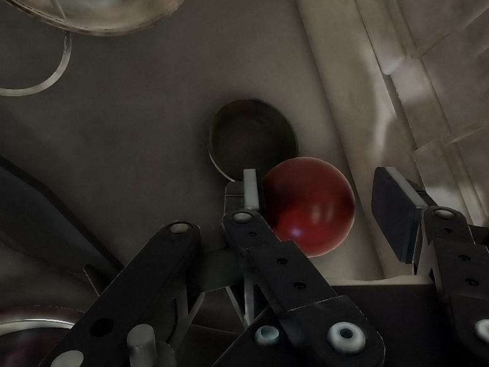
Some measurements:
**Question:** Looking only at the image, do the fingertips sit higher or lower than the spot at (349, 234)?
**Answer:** The fingertips are higher in the image.

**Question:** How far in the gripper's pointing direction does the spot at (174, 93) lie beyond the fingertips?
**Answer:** Still 3.2 cm.

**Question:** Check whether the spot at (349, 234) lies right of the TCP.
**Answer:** Yes

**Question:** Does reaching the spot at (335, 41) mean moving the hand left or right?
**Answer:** From what I can see, right.

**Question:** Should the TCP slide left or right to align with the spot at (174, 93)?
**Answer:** Left for the spot at (174, 93).

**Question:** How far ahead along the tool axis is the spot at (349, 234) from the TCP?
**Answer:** Approximately 0.8 cm.

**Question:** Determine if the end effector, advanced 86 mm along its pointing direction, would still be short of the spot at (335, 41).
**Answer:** No

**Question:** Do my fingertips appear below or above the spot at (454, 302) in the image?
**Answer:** In the image, the fingertips are above the spot at (454, 302).

